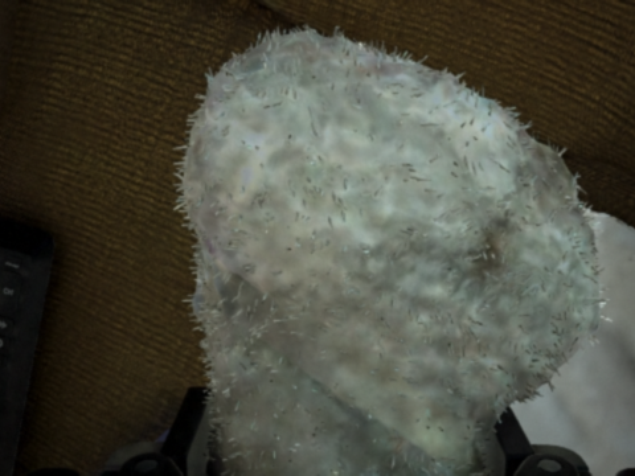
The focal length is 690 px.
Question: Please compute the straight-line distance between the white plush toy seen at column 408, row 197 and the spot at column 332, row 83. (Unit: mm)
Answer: 28

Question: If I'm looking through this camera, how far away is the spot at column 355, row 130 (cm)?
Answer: 14

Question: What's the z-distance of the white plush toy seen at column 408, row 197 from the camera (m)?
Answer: 0.14

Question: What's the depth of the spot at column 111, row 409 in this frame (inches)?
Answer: 14

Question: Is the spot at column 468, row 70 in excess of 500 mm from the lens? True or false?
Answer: false

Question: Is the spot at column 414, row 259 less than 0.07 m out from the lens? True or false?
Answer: false

